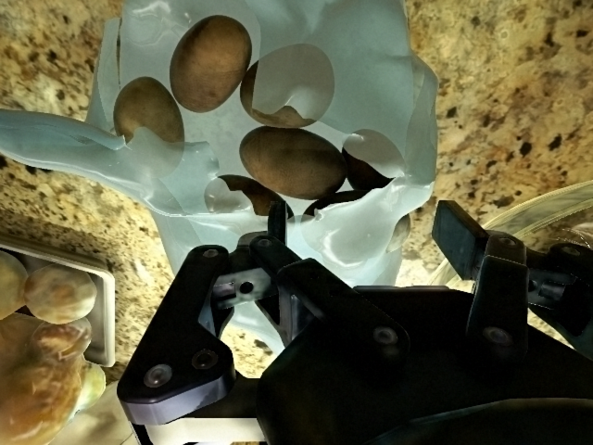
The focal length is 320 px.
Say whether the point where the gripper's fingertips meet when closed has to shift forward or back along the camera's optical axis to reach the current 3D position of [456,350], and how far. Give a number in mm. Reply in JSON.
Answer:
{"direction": "back", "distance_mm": 93}

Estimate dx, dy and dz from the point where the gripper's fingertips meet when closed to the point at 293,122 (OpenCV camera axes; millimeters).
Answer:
(-34, -64, 57)

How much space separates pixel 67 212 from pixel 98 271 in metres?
0.07

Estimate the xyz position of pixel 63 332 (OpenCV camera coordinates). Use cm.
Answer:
(-25.2, 11.9, 34.9)

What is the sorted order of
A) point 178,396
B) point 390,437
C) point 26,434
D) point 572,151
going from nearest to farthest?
point 390,437
point 178,396
point 572,151
point 26,434

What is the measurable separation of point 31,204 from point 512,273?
414 millimetres

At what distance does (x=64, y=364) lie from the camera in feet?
1.17

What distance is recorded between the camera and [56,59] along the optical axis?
25.8cm

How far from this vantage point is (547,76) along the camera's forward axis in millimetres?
236

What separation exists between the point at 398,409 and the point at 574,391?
3.8 cm

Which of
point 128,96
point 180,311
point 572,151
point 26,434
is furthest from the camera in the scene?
point 26,434

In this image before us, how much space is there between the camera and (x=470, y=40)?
0.748ft

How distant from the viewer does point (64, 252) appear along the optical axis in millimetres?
350

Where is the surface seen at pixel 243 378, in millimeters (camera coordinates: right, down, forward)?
(-13, 38, 78)

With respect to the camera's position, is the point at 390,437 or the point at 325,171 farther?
the point at 325,171

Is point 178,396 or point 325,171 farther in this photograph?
point 325,171

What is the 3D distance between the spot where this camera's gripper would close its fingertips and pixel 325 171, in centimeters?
6.8

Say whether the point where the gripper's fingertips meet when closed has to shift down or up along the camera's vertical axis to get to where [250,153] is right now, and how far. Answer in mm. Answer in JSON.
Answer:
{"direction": "up", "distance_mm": 46}

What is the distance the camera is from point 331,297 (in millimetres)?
84

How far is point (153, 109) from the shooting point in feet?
0.75

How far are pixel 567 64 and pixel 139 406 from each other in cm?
31.8

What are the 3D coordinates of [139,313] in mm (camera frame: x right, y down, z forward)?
(-198, 115, 407)

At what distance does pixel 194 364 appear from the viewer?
0.233 ft

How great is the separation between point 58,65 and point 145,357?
0.29 m

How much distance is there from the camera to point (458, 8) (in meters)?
0.22

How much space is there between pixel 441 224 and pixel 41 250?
38.5 centimetres

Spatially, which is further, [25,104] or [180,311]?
[25,104]
